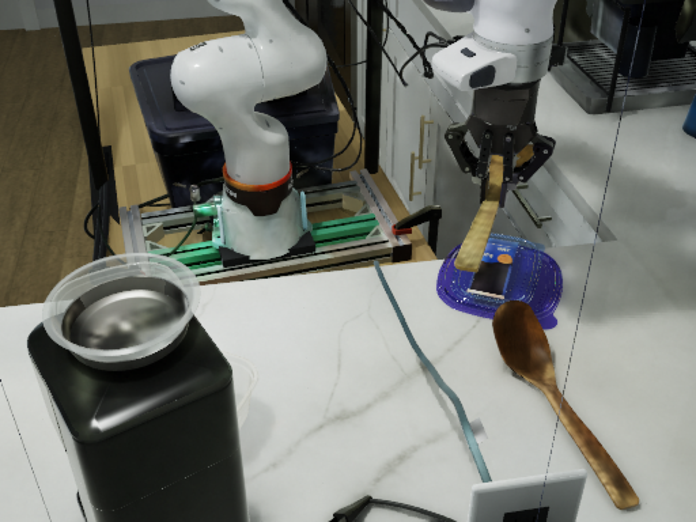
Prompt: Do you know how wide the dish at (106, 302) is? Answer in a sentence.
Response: The real-world width of the dish at (106, 302) is close to 12.6cm.

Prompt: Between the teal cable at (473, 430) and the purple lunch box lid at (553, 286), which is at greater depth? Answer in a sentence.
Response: Comparing the purple lunch box lid at (553, 286) and the teal cable at (473, 430), the more distant object is the purple lunch box lid.

